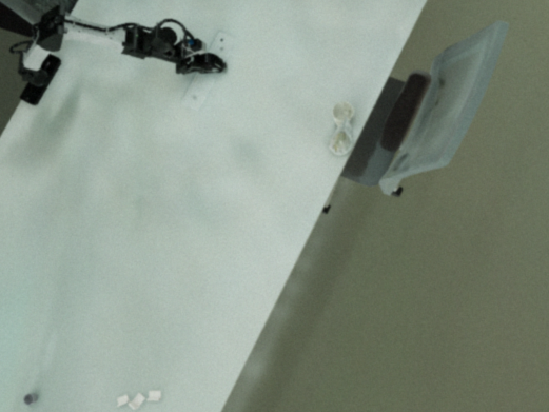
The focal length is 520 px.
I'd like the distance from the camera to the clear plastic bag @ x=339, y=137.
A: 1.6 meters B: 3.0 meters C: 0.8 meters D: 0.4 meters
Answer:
A
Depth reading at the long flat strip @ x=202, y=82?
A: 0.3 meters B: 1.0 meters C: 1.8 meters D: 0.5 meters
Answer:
C
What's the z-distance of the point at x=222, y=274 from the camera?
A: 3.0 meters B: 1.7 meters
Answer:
B
